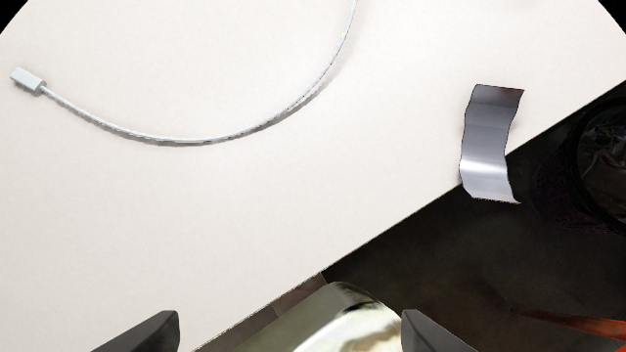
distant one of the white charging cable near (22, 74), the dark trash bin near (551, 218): dark trash bin
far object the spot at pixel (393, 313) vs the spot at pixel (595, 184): spot at pixel (595, 184)
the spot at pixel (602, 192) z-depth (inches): 29.2
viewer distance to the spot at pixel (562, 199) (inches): 34.4
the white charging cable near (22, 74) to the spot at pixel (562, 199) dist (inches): 37.7
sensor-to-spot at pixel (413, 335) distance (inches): 4.0
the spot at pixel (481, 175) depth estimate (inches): 10.1
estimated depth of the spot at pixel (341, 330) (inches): 11.4
